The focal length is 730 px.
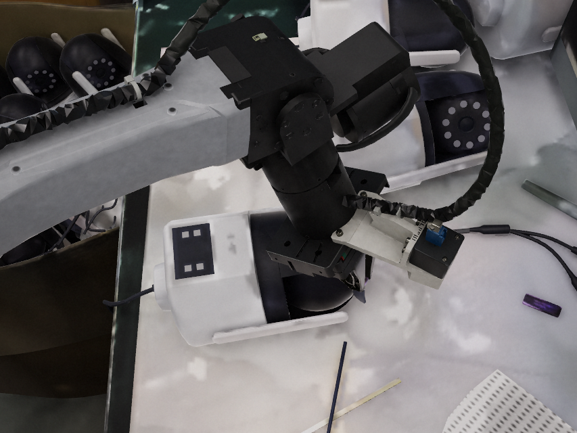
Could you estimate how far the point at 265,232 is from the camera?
713 mm

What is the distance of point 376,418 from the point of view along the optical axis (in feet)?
2.402

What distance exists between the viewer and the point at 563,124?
888 millimetres

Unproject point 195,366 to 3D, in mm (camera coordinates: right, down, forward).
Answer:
(-99, 159, 779)

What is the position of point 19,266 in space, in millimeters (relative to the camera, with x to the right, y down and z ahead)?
(-379, 71, 1035)

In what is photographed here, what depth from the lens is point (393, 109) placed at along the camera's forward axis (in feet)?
1.755

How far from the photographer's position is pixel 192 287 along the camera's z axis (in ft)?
2.248

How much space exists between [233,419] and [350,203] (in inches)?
12.01

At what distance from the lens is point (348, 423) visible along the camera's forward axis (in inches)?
28.82

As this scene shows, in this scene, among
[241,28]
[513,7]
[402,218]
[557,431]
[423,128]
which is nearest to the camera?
[241,28]

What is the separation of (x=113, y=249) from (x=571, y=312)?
62.7cm

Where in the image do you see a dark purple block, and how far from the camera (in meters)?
[550, 310], 0.767 meters

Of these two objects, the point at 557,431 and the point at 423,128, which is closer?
the point at 557,431

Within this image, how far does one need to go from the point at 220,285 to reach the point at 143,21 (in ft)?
1.704

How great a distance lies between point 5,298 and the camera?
110.1cm

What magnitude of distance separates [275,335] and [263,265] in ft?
0.396

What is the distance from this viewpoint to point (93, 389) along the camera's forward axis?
5.115 feet

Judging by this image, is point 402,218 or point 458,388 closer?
point 402,218
